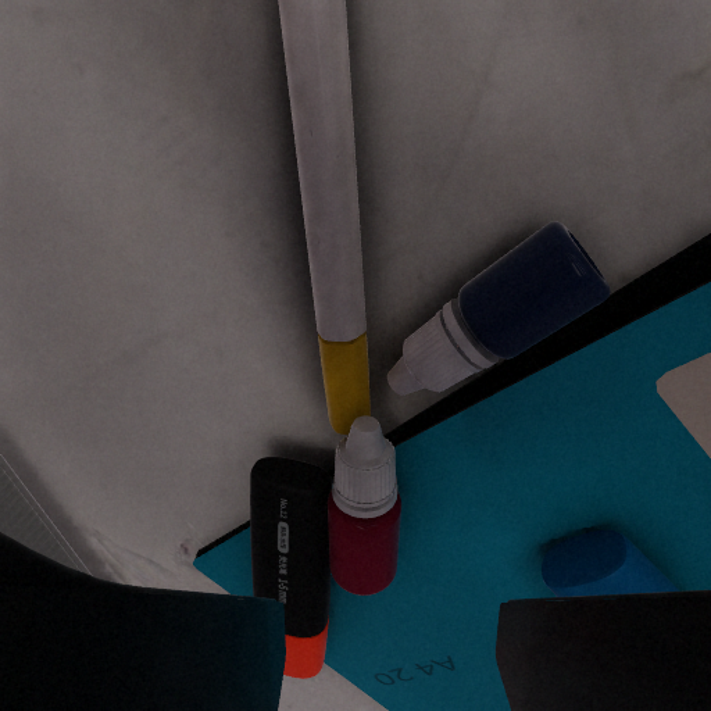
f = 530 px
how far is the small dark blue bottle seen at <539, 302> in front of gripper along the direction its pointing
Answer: 3.5 centimetres.
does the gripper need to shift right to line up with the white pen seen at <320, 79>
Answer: No.
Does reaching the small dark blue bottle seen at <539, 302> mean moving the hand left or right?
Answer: Right.
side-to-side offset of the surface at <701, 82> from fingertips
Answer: Right by 6.1 centimetres.
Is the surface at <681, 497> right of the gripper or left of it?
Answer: Right.
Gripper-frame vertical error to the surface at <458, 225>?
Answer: Up by 6.4 centimetres.
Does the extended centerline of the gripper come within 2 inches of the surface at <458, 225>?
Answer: No.
